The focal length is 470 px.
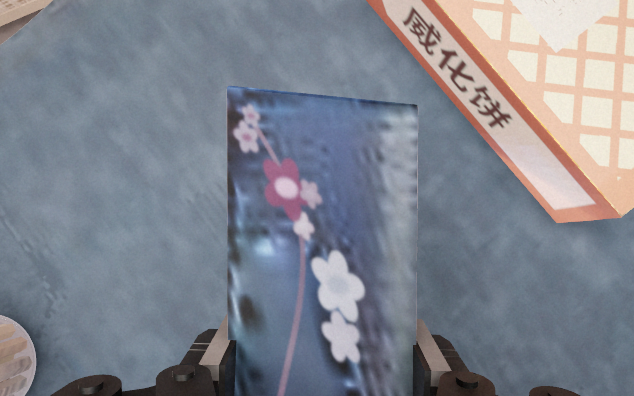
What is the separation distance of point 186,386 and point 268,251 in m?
0.041

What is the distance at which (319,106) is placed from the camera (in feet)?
0.437

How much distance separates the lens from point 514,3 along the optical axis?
0.674 ft

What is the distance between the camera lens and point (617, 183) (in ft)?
0.645

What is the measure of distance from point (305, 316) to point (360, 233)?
27 millimetres

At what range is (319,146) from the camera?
0.132 meters

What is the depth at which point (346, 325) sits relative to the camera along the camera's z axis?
0.420 feet

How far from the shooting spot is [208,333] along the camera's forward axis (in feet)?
0.464

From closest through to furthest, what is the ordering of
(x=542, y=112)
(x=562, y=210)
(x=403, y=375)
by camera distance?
(x=403, y=375) → (x=542, y=112) → (x=562, y=210)

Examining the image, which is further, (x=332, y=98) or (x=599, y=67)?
(x=599, y=67)

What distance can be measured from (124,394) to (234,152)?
66 millimetres

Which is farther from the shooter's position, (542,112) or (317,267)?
(542,112)

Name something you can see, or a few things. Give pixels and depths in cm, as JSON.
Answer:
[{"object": "dark blue box", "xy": [294, 158], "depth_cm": 13.2}]

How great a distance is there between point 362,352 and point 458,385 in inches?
1.17

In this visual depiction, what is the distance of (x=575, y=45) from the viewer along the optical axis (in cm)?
20.4

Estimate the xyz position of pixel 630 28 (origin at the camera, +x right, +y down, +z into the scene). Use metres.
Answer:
(0.136, -0.074, 0.204)

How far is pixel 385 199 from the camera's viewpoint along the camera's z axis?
0.131 m

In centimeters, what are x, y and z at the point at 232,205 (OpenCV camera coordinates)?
(-2.4, 0.2, 13.1)
